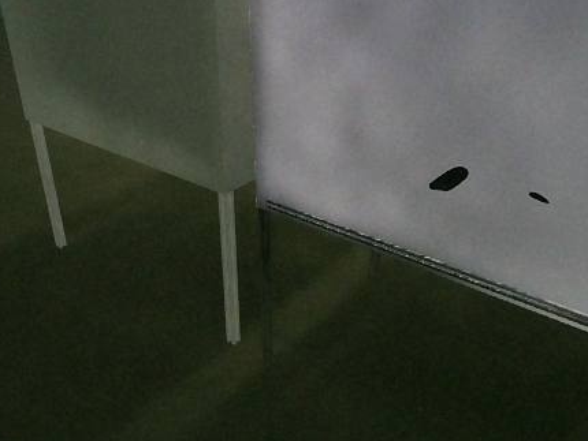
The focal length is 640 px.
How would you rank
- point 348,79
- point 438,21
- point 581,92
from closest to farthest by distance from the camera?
point 581,92 < point 438,21 < point 348,79

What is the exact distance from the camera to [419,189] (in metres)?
1.738

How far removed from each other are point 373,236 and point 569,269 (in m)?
0.531

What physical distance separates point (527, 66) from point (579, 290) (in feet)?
1.788

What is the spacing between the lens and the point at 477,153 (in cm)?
159.7

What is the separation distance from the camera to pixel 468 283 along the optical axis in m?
1.763

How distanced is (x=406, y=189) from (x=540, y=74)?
0.457m

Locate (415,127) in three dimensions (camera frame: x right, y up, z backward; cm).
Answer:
(30.6, 23.6, -167.3)

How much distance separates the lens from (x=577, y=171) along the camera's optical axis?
1472 millimetres

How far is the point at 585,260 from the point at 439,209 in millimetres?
364

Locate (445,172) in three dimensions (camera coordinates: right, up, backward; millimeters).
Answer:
(381, 121, -1672)

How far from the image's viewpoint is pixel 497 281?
1.706 meters

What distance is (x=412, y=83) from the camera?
64.12 inches

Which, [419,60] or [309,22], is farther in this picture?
[309,22]

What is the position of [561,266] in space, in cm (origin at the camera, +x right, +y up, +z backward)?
(63.3, -11.1, -158.5)

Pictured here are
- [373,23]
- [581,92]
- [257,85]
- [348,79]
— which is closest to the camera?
[581,92]

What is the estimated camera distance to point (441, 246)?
69.63 inches

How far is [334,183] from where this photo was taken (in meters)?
1.908

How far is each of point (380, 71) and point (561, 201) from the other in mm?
533

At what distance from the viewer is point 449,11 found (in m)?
1.502

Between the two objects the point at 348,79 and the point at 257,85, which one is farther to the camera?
the point at 257,85

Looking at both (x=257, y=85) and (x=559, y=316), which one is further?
(x=257, y=85)

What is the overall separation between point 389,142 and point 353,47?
0.871ft
